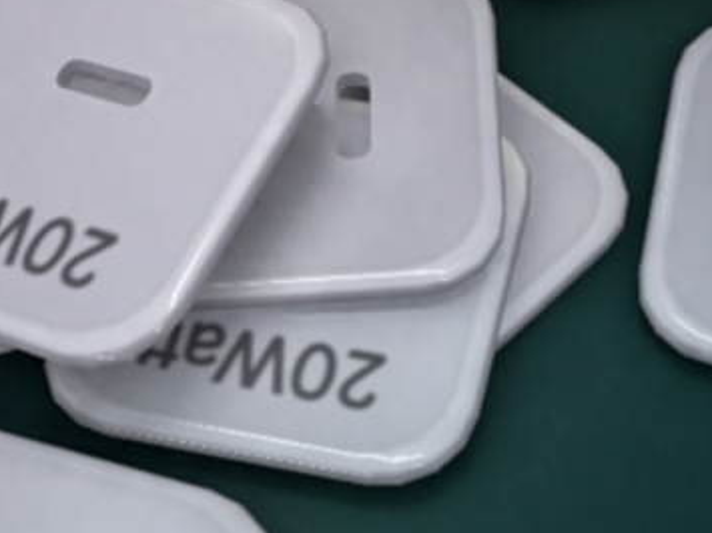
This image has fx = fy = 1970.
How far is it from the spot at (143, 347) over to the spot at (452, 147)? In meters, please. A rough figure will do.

roughly 0.03 m

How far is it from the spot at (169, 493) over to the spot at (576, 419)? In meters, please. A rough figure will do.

roughly 0.03 m

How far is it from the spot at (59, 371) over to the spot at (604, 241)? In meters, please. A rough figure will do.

roughly 0.04 m

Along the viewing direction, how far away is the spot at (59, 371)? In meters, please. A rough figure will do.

It's roughly 0.14 m from the lens.

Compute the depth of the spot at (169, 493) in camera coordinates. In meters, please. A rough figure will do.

Somewhere near 0.14 m.

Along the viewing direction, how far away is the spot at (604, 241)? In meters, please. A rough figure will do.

0.15 m or so.

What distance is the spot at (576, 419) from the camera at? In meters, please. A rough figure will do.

Maybe 0.14 m.

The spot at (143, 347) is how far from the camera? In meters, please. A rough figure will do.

0.13 m, roughly.

